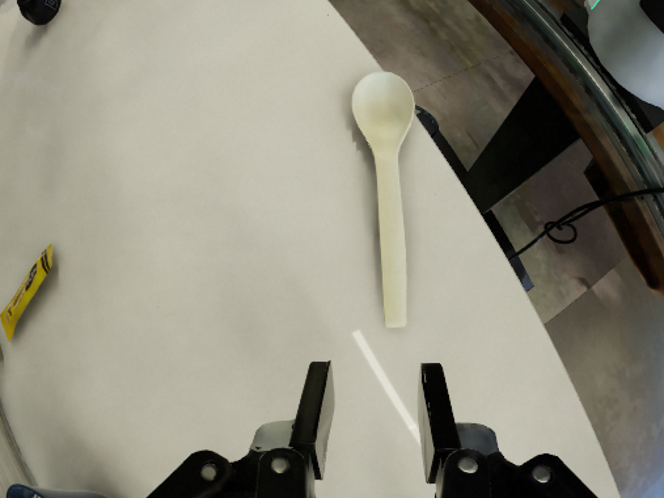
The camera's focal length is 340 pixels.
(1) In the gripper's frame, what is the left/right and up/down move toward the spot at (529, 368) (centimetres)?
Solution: right: 8.7 centimetres / down: 4.6 centimetres
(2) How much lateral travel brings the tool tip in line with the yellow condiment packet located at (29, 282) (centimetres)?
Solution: left: 27.6 centimetres
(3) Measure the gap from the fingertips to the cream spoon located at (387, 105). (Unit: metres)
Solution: 0.152 metres
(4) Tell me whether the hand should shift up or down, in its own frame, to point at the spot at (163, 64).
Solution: up
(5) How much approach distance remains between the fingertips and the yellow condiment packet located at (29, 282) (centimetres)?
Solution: 5.0 centimetres
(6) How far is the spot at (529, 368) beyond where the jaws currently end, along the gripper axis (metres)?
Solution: 0.045 metres
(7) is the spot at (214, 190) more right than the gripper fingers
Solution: nope
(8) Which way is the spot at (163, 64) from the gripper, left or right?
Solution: left
